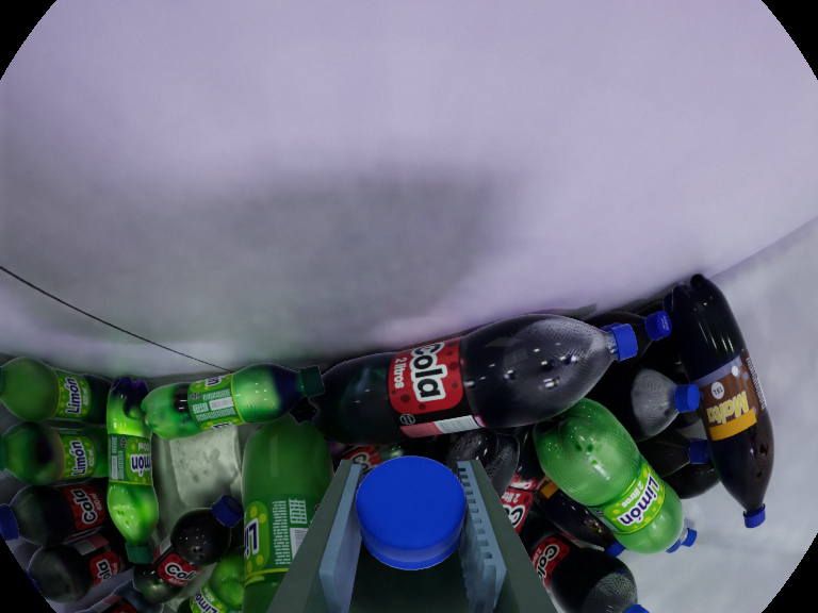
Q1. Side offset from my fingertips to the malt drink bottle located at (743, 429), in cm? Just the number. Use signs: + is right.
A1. 34.0

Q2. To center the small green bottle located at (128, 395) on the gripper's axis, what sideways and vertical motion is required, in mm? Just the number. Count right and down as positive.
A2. [-287, 39]

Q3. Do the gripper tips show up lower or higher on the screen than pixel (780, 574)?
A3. higher

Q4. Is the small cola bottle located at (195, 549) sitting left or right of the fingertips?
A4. left

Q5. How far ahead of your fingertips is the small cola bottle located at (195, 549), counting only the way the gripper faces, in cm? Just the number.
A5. 9.0

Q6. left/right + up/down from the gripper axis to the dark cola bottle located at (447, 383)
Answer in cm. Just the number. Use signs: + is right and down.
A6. [3.1, 1.3]

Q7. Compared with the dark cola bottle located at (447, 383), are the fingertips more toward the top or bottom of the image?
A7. bottom

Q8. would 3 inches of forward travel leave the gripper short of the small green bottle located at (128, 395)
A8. yep

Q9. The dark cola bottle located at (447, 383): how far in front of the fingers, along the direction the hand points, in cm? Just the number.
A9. 16.7

